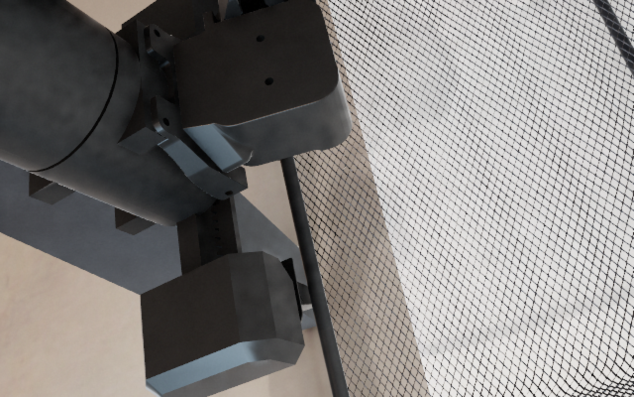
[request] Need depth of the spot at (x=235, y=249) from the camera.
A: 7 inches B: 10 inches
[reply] B
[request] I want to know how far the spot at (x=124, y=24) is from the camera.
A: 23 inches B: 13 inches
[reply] B
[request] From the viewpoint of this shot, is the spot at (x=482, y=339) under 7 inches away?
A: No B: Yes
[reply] A
